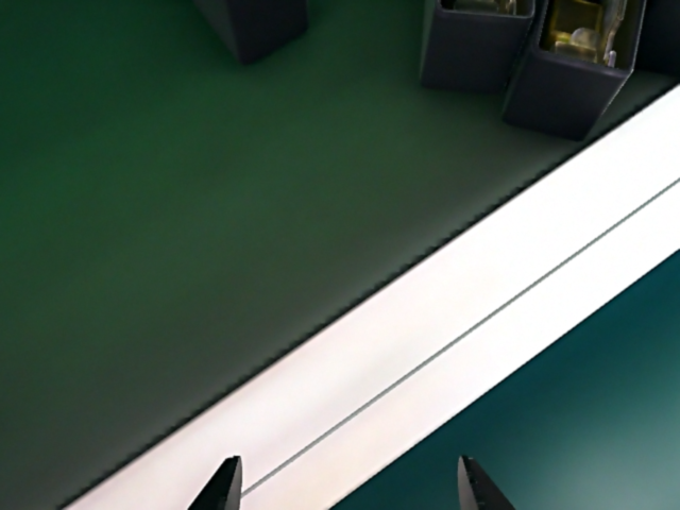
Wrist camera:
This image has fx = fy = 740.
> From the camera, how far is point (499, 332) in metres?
~0.190 m
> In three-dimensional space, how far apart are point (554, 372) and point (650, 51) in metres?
~0.100 m
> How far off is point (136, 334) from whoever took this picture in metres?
~0.207 m
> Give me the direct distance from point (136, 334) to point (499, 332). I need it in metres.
~0.100 m
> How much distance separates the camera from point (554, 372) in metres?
~0.204 m
